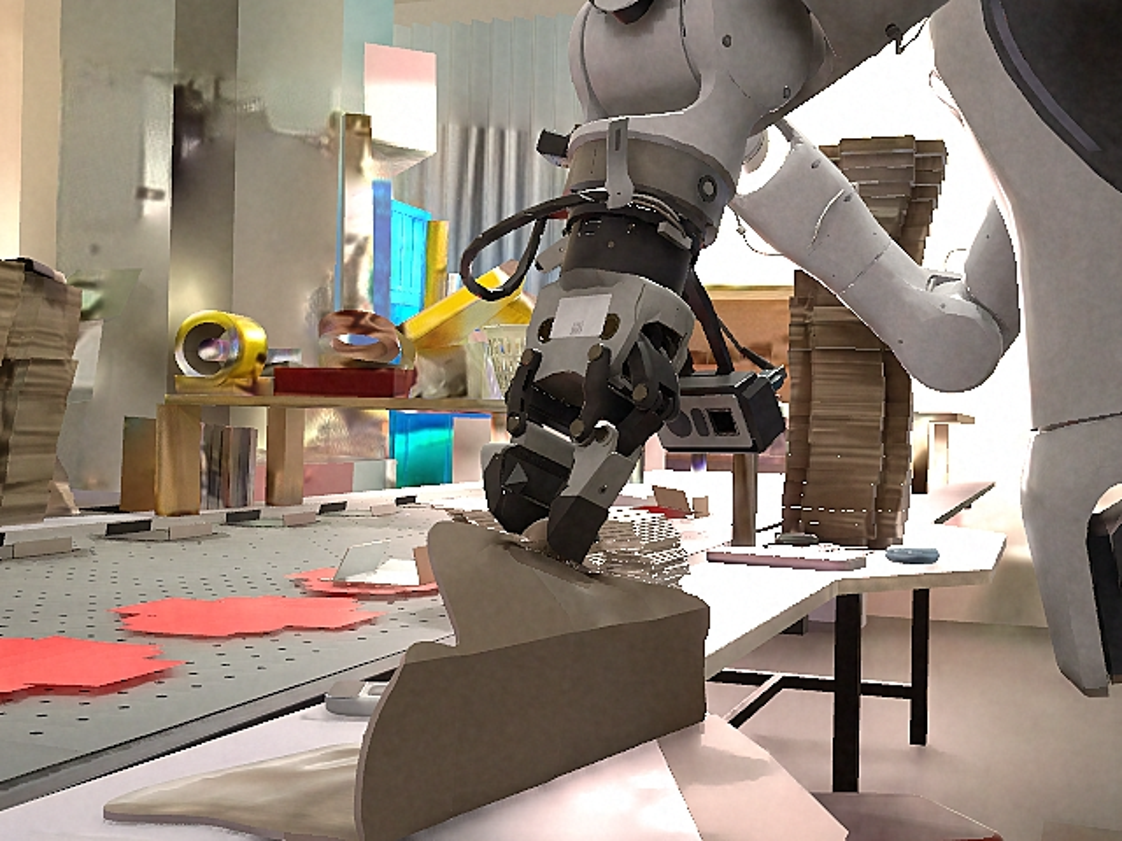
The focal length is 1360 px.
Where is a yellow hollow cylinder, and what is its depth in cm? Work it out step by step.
Position in the image: (193, 351)
Opposite edges: (175, 353), (268, 353)
Size in pixels = 268 - 175 = 93 px
Physical size ≈ 13.9 cm
Depth = focal length · physical size / size in pixels = 1360 · 13.9 / 93 = 203.3 cm
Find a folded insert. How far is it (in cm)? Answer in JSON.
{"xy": [419, 573], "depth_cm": 119.0}
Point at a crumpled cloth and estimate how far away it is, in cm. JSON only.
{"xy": [516, 717], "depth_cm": 53.1}
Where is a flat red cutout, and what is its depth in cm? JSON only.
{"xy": [116, 657], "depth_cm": 81.2}
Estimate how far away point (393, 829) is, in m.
0.473
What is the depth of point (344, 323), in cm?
198.1
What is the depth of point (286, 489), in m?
2.225
